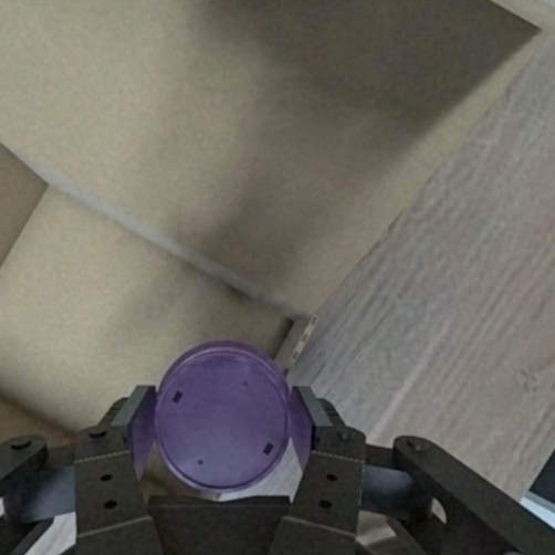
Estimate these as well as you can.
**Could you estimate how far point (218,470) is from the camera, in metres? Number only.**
0.120

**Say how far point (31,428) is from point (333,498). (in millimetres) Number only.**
220

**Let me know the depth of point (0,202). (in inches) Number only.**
8.7

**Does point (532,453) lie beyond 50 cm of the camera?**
no

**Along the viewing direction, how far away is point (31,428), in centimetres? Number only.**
20.7

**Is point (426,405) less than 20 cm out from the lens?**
no

